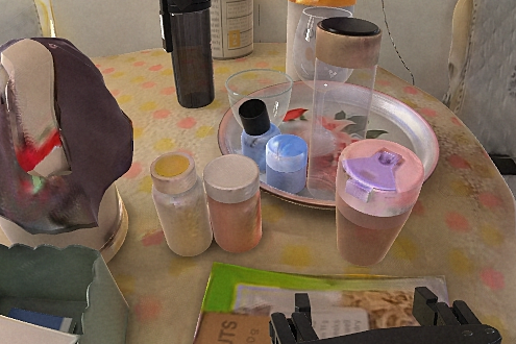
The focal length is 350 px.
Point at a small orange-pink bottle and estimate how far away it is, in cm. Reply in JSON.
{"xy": [239, 229], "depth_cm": 32.6}
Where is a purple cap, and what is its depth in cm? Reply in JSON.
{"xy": [91, 128], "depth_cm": 26.3}
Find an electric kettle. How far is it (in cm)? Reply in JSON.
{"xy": [32, 57], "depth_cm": 21.7}
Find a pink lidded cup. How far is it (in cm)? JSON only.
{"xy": [372, 235], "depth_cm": 29.4}
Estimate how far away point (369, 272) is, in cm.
33.2
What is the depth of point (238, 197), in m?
0.302
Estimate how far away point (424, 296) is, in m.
0.169
